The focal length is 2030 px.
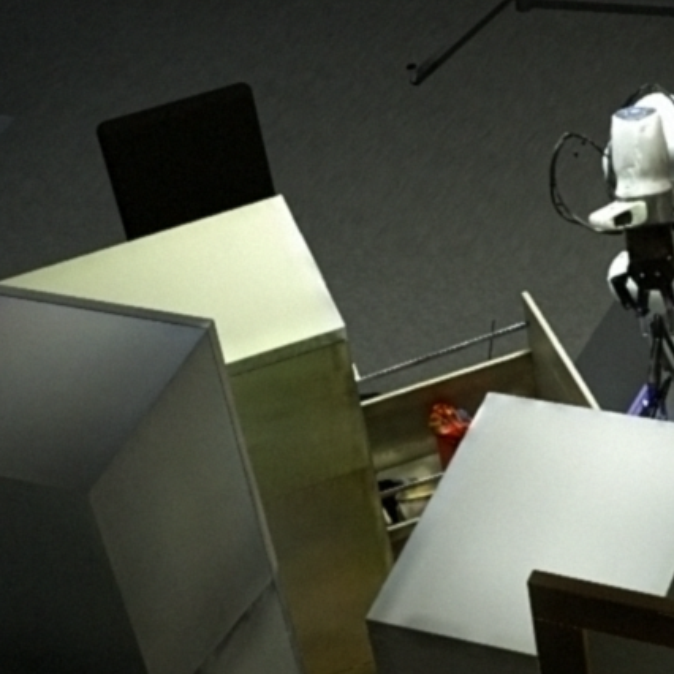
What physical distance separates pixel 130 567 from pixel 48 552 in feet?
0.311

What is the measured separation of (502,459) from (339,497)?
43.1 centimetres

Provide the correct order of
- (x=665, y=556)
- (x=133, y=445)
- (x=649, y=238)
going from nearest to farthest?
(x=133, y=445)
(x=665, y=556)
(x=649, y=238)

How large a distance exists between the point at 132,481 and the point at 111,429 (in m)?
0.064

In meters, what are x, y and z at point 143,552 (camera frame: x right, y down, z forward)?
(-0.223, 0.249, 2.333)

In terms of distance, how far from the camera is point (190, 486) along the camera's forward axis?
241.3 centimetres

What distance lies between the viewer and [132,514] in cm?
229.7

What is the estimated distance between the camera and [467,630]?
2677 mm

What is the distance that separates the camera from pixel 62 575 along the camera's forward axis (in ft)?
7.633

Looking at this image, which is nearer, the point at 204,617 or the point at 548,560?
the point at 204,617

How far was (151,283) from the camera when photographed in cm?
323.3

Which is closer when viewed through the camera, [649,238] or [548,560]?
[548,560]

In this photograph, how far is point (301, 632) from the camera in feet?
11.250

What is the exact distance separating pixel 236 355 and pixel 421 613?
1.815ft

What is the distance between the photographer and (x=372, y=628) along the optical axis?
8.958 ft

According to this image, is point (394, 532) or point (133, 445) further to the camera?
point (394, 532)

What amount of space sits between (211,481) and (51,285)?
909 mm

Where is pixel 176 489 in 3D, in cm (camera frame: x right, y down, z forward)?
(-18.9, 17.9, 238.2)

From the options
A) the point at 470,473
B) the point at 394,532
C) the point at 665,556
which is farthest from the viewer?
the point at 394,532

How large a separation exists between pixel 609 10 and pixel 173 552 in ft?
7.367

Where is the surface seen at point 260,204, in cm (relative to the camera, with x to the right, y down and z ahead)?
(-12.6, -21.7, 335.0)

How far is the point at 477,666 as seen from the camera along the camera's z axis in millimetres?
2689

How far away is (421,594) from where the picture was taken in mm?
2742
